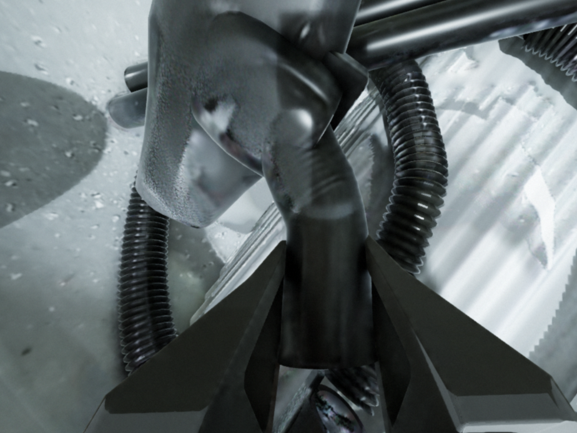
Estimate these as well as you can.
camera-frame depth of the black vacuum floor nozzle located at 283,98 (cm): 9.5
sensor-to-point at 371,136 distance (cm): 22.0
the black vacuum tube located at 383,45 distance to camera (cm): 15.9
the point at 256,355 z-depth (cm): 9.9
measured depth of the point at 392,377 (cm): 8.5
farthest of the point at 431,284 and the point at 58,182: point at 58,182
